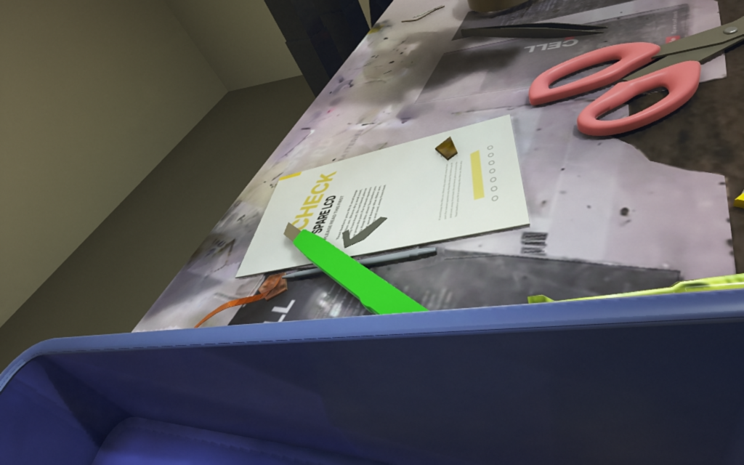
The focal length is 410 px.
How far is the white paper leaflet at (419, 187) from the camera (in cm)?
30.0
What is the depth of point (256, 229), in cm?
32.1
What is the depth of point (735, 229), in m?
0.174
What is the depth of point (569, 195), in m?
0.221
